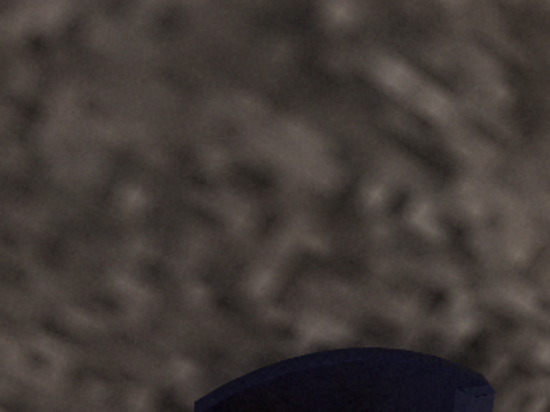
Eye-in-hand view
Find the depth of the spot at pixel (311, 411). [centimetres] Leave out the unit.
7.0
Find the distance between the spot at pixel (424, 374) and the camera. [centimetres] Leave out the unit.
6.9
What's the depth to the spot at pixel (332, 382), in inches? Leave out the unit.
2.7
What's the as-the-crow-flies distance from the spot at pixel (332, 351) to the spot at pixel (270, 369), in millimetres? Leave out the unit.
8
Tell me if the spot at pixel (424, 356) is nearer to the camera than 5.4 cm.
Nope
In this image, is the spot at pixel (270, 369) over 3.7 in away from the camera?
Nope
